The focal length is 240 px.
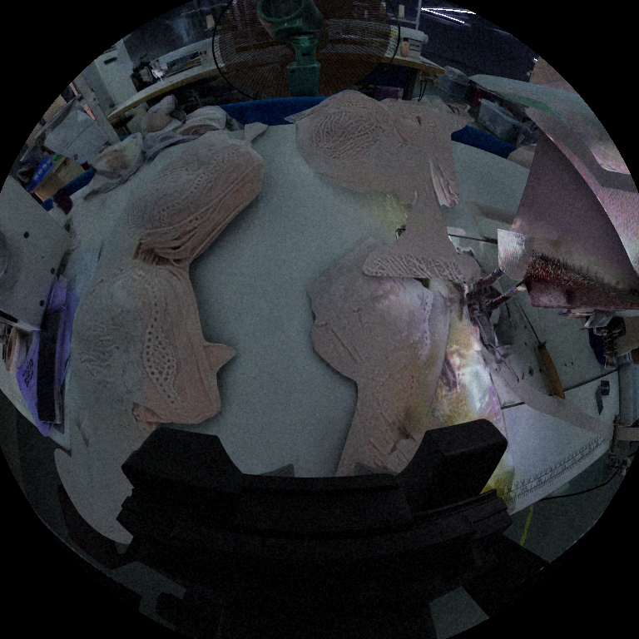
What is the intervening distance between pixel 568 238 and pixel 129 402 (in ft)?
0.973

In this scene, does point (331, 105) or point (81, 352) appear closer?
point (81, 352)

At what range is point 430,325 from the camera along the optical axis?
0.584ft

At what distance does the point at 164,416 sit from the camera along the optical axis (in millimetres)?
142

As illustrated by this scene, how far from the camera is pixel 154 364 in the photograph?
0.468 ft

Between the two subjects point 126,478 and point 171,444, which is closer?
point 171,444

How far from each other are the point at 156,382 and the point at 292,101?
56.9cm

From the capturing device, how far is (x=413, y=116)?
0.287 m

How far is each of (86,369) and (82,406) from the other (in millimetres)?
52

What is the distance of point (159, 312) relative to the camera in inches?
5.78

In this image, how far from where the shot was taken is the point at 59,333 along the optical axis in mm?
180

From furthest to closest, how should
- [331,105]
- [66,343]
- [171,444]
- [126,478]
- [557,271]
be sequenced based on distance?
[331,105] > [66,343] > [126,478] > [557,271] > [171,444]

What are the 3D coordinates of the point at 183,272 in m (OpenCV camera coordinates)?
(-0.126, -0.043, 0.191)

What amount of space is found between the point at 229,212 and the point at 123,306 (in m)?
0.131

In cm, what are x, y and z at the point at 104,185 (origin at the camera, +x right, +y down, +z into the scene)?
(-43.0, -26.7, 27.8)

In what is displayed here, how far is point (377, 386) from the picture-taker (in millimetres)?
165

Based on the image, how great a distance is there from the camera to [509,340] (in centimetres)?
17.8

